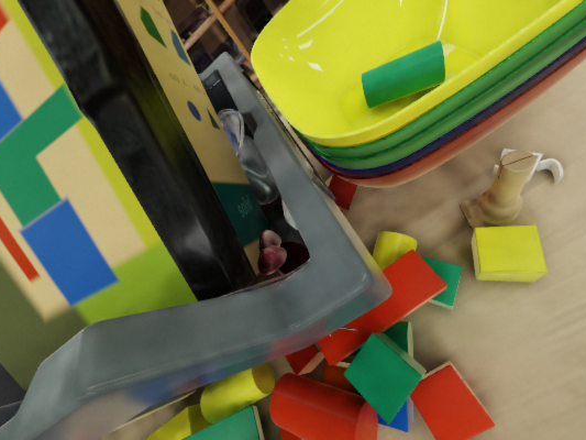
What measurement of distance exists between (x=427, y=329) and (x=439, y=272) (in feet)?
0.150

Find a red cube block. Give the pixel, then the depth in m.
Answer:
(459, 406), 0.125 m

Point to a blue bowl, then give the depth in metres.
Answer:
(382, 169), 0.134 metres

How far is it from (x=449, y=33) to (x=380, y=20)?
6.4cm

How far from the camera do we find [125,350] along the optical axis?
0.072 meters

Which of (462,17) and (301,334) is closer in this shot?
(301,334)

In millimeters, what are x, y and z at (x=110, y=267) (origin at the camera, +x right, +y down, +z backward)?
(-103, 27, -139)

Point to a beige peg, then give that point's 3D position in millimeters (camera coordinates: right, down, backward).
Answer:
(478,209), at (133, -7, -166)

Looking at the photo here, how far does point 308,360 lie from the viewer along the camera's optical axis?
0.586 feet

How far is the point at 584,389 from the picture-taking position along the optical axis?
12.3 centimetres

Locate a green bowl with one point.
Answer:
[512,59]

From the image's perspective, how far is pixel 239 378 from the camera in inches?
7.79

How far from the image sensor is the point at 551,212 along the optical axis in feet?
0.516

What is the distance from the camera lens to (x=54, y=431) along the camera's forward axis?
0.071m

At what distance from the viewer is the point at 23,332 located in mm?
169

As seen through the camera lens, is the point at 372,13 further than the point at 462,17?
Yes

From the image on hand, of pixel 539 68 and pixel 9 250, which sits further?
pixel 9 250

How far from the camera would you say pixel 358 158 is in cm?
12.8

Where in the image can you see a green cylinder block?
(383, 77)

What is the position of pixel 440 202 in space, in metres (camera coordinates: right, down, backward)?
(0.125, -0.014, -0.197)

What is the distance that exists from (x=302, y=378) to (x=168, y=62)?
221 millimetres

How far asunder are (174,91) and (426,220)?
205mm

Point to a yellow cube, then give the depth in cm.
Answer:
(516, 261), 13.5 cm
